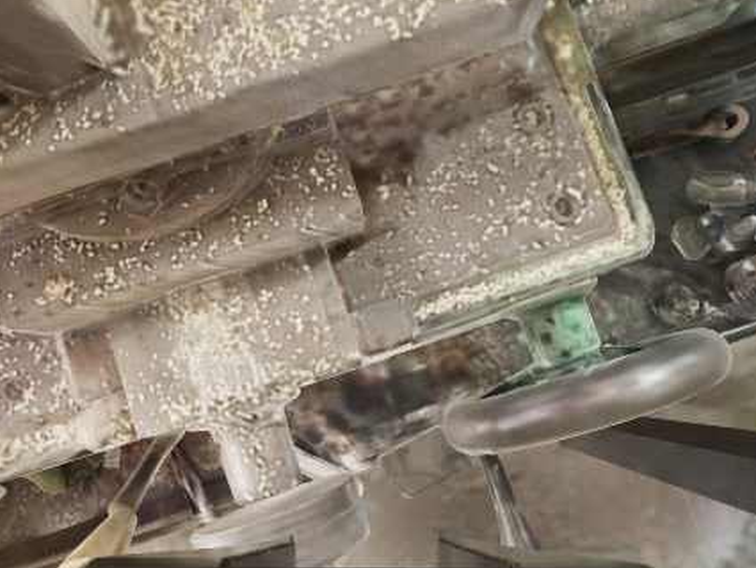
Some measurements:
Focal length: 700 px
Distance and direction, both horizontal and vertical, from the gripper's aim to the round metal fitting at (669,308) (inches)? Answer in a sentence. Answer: Lining the jaws up with the round metal fitting at (669,308) requires a translation of 8.3 inches to the right and 1.4 inches up.
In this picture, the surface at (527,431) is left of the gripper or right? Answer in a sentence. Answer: Relative to my fingers, the surface at (527,431) is on my right.
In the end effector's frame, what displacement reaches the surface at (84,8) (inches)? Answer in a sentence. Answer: Shift 2.6 inches to the left, 5.1 inches up and 0.6 inches forward.
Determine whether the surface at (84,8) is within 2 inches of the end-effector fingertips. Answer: nope
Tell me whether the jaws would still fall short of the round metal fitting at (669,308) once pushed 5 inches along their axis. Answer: yep
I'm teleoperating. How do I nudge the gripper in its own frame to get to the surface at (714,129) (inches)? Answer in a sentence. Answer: Your fingertips get to the surface at (714,129) if you move the hand 9.7 inches to the right, 6.3 inches up and 13.3 inches forward.
